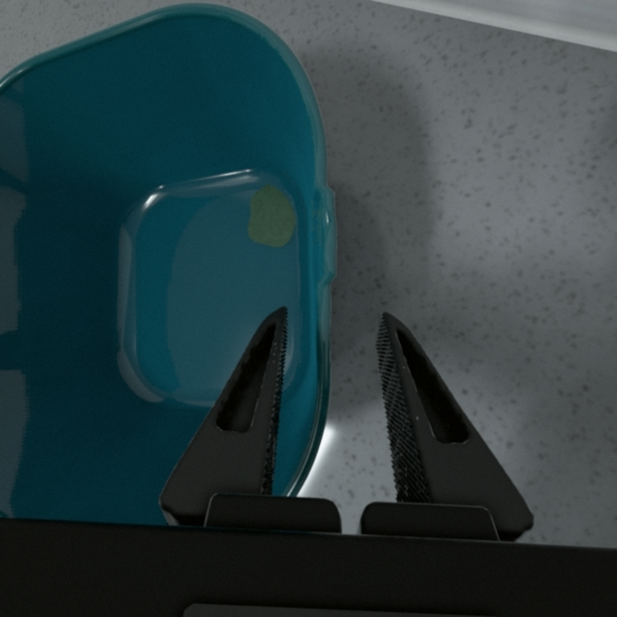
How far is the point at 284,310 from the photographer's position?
0.119 meters

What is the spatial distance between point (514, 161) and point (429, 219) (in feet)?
0.161

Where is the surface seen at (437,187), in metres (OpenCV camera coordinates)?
(0.070, -0.066, 0.195)

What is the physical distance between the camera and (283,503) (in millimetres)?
62

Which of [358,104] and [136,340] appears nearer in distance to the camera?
[358,104]

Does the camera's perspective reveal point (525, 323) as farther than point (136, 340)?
No

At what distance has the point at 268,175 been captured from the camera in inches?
8.76

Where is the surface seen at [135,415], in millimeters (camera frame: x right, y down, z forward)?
(-110, 68, 228)

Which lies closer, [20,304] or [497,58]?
[497,58]

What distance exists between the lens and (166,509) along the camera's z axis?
6.5 centimetres

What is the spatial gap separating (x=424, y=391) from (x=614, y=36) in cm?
20.1

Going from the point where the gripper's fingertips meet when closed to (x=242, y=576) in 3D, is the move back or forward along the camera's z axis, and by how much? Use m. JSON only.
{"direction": "back", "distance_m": 0.078}

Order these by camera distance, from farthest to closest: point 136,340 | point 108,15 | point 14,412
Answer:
point 108,15, point 136,340, point 14,412

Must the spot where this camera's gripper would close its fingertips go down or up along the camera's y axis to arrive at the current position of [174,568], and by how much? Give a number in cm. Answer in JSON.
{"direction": "down", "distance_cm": 3.1}

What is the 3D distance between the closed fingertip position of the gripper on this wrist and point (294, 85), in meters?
0.087

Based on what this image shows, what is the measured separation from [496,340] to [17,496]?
0.244 m

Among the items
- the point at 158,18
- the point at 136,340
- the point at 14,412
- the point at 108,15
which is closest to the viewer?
the point at 158,18

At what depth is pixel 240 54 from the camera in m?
0.150

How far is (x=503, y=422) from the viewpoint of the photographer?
0.178 metres

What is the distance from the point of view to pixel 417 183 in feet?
0.651

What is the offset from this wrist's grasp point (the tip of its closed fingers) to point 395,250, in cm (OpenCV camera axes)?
(4.0, -3.7, 7.3)

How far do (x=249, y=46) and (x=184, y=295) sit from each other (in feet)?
0.488

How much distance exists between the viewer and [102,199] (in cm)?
23.9

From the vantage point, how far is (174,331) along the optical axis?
241mm

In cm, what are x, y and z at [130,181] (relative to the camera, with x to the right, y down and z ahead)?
(-11.9, -8.5, 24.0)

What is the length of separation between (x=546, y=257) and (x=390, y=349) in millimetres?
121

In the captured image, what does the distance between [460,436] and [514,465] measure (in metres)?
0.120
